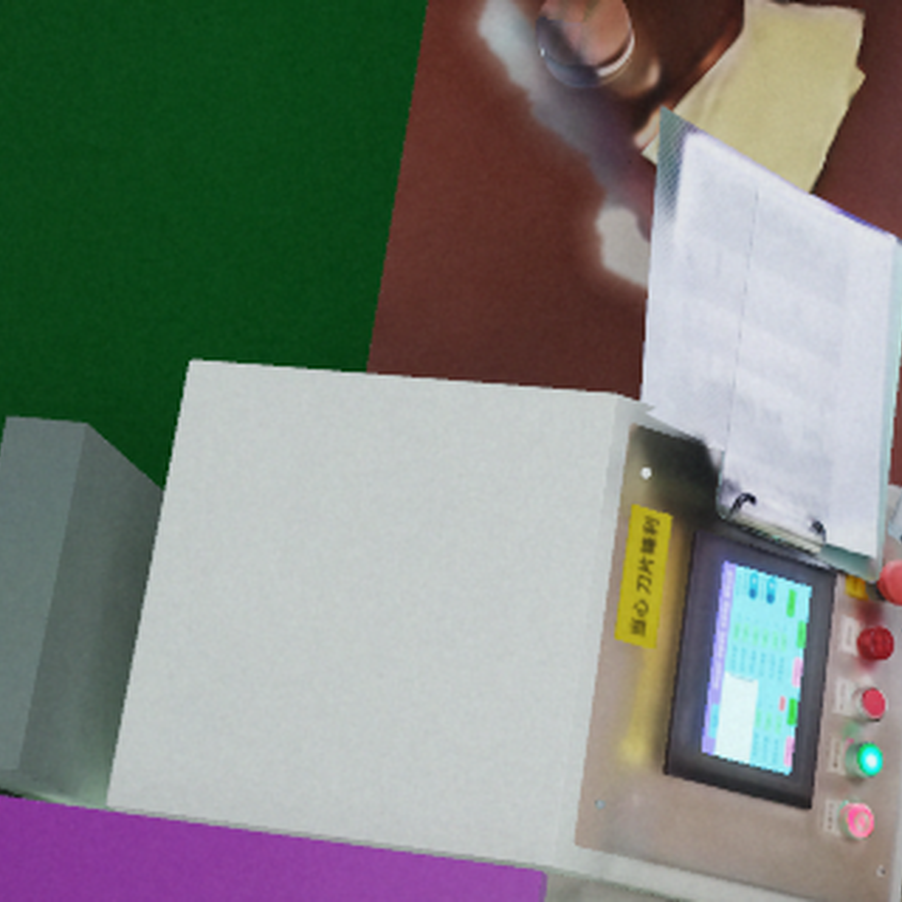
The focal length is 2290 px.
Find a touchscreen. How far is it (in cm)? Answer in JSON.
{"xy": [751, 742], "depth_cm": 184.7}
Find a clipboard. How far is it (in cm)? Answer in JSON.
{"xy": [768, 342], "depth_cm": 193.9}
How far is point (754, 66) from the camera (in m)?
2.48
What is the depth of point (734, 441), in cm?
189.5
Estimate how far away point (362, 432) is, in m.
1.90
